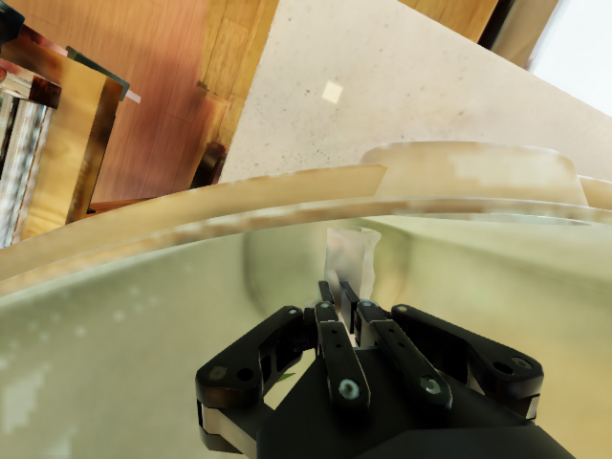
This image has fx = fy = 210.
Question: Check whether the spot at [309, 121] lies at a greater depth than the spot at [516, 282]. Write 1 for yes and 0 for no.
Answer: 1

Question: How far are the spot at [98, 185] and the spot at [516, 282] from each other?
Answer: Close to 157.0 cm.

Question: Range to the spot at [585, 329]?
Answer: Somewhere near 11.2 cm.

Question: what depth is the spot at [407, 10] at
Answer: Estimated at 21.3 cm.

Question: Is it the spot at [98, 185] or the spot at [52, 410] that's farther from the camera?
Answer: The spot at [98, 185] is further away.

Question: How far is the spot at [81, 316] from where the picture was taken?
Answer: The depth is 8.3 cm.

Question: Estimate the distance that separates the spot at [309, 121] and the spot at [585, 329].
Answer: Around 25.1 cm, point to point.

